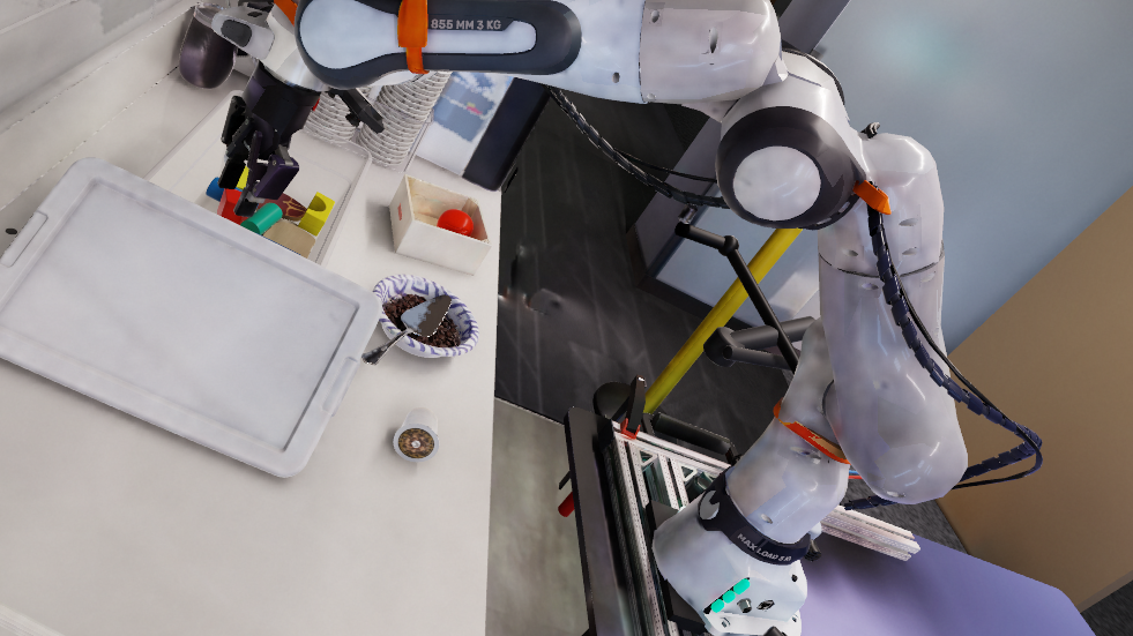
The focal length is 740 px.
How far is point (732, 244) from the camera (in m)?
1.338
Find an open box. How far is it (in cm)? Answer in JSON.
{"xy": [420, 233], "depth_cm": 109.1}
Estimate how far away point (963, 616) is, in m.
1.282
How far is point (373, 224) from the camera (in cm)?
113.7
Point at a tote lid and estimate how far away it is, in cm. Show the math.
Pixel: (114, 337)
Opposite edges: (12, 240), (343, 398)
Size in pixels = √((343 - 12)² + (398 - 240)²) = 367 px
Physical size ≈ 33.6 cm
Depth = focal length × physical size / size in pixels = 740 × 33.6 / 367 = 67.7 cm
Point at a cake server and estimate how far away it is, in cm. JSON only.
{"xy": [423, 314], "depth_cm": 96.8}
